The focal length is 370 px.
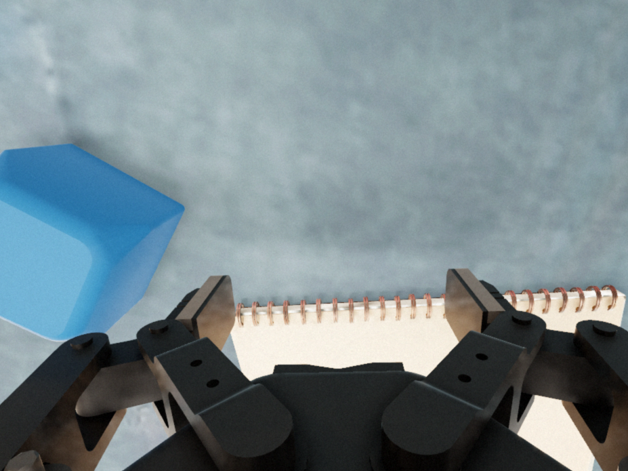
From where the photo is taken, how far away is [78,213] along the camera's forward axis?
142 mm

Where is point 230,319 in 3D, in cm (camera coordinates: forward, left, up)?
(14.8, 3.2, -3.4)

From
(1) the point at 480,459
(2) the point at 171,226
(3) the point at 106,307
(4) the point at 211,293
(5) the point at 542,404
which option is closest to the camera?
(1) the point at 480,459

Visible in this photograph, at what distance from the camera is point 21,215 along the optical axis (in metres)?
0.137

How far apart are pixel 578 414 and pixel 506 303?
0.120 ft

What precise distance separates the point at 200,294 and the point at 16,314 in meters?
0.079

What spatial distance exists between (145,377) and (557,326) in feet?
0.651

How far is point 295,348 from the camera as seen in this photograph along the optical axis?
205mm

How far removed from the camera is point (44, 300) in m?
0.146

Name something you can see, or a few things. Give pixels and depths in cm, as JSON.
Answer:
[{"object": "blue toy block", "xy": [41, 242], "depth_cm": 13.9}]

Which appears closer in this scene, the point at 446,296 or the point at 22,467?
the point at 22,467

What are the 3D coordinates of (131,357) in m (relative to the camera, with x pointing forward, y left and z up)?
(0.103, 0.049, -0.034)

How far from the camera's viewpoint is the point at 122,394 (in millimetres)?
103

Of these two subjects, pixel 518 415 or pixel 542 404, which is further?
pixel 542 404

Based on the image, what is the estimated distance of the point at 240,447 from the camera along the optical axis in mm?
56

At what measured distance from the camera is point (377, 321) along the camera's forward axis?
0.649ft

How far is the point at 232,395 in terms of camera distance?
0.071 meters
